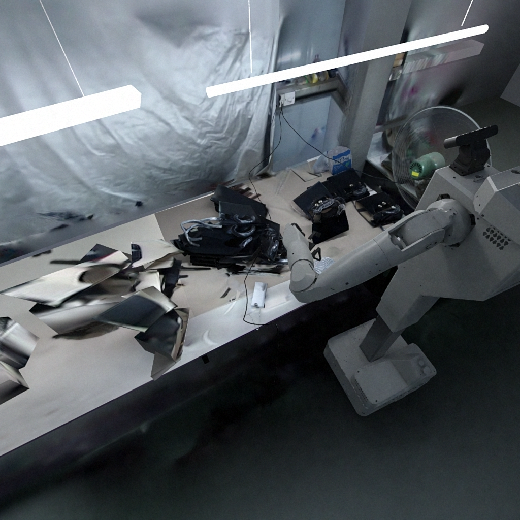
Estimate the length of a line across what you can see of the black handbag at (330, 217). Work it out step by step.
Physical span: about 22.9 cm
Edges: (311, 226), (345, 211)
Span in the image = sqrt((345 - 311)^2 + (226 - 211)^2) = 37 px
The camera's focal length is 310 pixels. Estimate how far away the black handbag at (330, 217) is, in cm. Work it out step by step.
Depth = focal length * physical span / span in the image = 310 * 22.9 / 37 = 191.9 cm
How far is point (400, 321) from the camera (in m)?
1.492
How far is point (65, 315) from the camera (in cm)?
150.7
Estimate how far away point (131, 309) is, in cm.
146.8
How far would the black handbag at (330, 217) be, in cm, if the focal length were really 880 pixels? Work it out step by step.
Depth = focal length * physical span / span in the image = 880 * 22.9 / 37 = 544.6 cm
